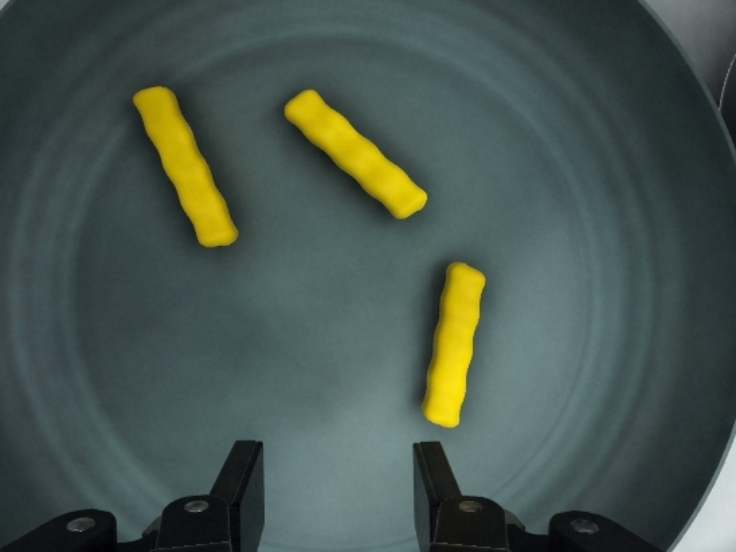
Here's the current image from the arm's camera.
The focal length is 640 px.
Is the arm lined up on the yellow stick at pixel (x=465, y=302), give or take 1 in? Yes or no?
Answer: No
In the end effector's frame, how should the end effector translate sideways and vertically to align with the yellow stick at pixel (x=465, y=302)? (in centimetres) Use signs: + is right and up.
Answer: [4.0, 3.9]
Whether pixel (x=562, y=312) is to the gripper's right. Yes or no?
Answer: Yes
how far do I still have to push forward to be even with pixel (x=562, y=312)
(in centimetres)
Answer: 6.0
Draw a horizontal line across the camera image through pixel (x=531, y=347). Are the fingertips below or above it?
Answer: Below
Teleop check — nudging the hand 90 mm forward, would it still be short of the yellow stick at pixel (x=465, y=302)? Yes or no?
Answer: No
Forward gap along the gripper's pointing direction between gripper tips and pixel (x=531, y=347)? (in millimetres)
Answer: 60
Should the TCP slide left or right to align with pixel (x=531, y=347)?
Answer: right
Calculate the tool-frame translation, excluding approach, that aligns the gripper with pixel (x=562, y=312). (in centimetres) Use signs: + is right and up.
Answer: [7.5, 3.4]
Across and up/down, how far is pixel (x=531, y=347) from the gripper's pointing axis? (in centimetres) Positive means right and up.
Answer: [6.5, 2.2]
